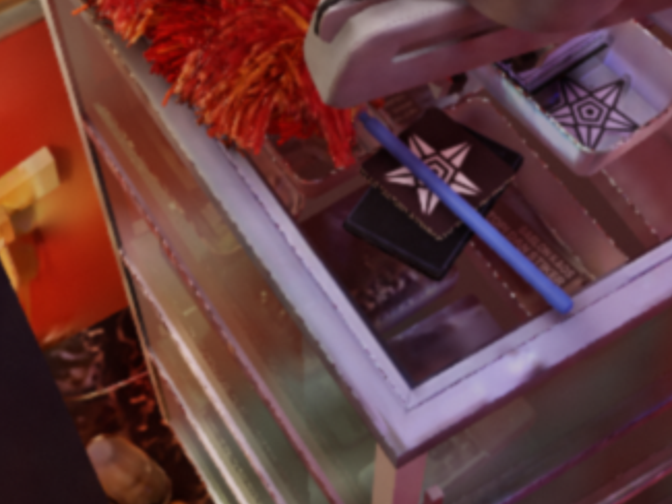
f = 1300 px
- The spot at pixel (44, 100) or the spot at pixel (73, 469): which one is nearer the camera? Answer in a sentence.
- Pretty sure it's the spot at pixel (73, 469).
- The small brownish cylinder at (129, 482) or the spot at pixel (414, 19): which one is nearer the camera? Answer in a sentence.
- Pretty sure it's the spot at pixel (414, 19).
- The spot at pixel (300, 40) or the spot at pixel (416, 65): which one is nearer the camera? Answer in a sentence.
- Pretty sure it's the spot at pixel (416, 65).
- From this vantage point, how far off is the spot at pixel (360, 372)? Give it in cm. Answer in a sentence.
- It's roughly 71.4 cm from the lens.
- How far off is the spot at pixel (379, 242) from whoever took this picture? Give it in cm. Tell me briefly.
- Looks like 74.3 cm.
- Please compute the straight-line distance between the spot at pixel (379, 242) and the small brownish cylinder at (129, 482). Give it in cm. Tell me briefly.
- Around 99.0 cm.
